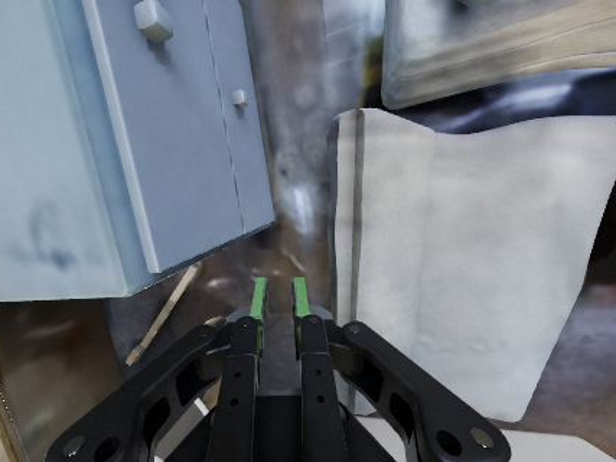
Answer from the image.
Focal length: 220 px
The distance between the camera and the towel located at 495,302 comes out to six inches.
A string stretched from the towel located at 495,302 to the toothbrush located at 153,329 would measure twelve inches.
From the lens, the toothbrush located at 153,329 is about nine inches away.
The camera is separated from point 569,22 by four inches.
